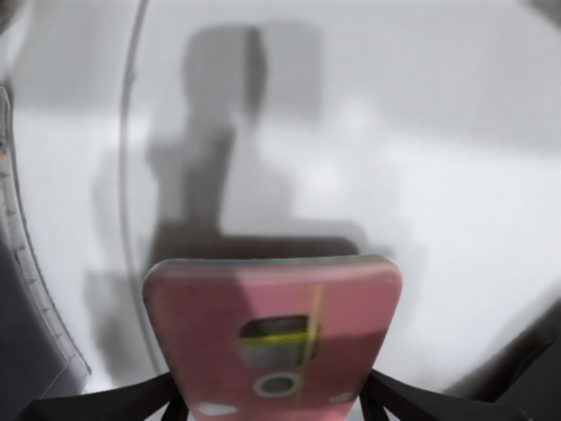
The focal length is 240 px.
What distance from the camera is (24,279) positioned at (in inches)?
3.22

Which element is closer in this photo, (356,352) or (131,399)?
(131,399)

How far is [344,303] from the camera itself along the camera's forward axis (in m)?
0.064

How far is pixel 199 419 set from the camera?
80 millimetres

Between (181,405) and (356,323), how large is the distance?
81 millimetres

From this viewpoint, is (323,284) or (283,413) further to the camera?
(283,413)

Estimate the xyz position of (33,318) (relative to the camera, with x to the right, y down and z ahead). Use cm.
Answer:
(-14.9, 6.5, 8.3)

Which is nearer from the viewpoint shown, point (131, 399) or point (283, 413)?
point (131, 399)

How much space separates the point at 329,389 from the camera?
0.259 feet

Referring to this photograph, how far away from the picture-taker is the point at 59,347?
98mm

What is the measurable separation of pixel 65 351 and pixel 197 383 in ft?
0.429

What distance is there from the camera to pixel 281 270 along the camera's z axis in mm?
60

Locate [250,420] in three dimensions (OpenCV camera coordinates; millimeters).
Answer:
(-14, 96, 83)

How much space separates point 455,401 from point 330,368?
4.5cm

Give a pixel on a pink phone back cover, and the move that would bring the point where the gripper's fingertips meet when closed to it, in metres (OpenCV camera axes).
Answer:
[287, 346], offset (0.004, -0.036, -0.025)

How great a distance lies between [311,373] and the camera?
0.240ft

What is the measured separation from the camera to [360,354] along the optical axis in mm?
73
